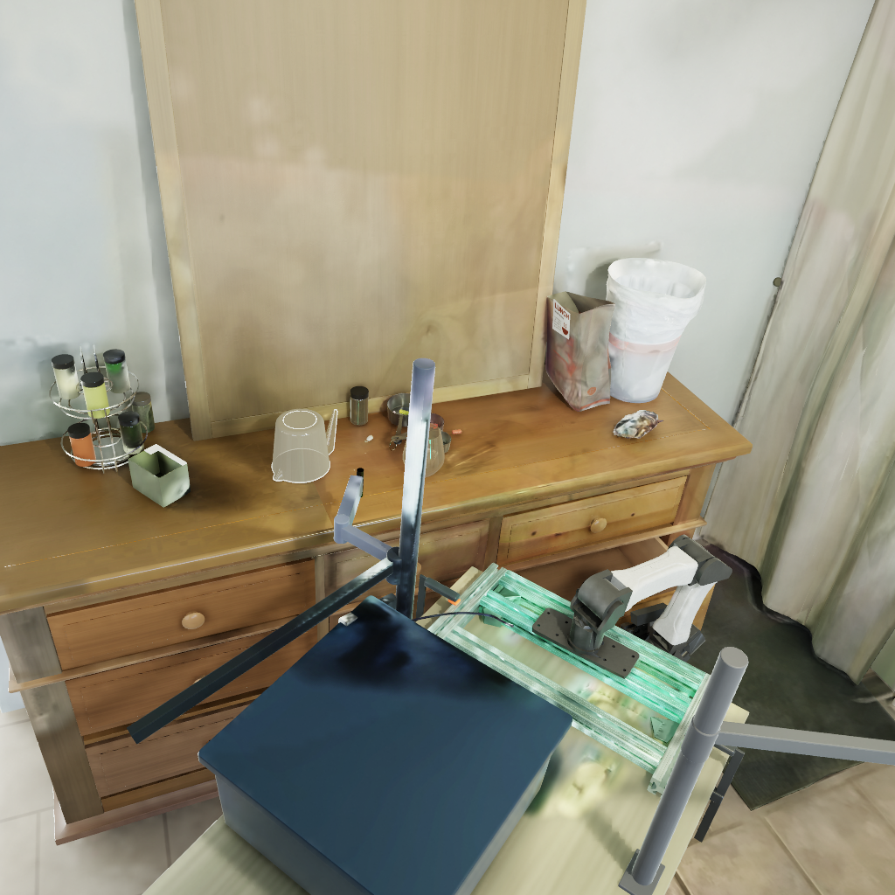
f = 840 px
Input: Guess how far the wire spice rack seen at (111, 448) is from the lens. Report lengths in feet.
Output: 6.1
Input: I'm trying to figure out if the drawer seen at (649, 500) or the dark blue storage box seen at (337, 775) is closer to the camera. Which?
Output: dark blue storage box
